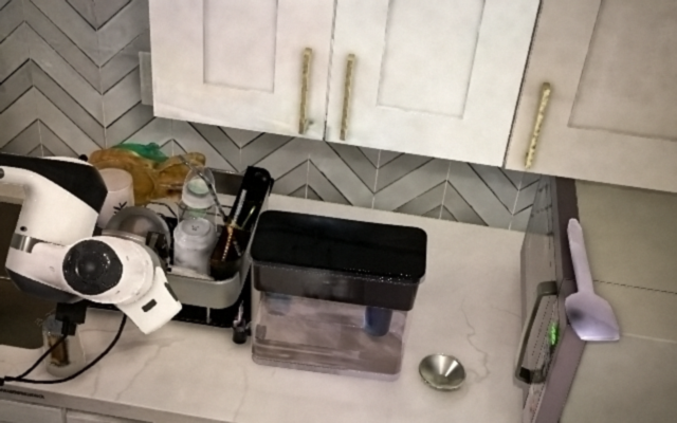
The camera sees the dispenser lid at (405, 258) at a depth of 153cm.
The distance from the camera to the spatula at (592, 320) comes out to 132cm.
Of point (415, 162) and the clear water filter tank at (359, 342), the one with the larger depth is point (415, 162).
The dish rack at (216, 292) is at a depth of 165cm.
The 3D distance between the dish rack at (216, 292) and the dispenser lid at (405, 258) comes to 35cm.
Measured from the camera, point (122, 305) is 128cm away.
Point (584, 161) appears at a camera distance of 153cm.
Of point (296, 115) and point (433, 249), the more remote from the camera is point (433, 249).
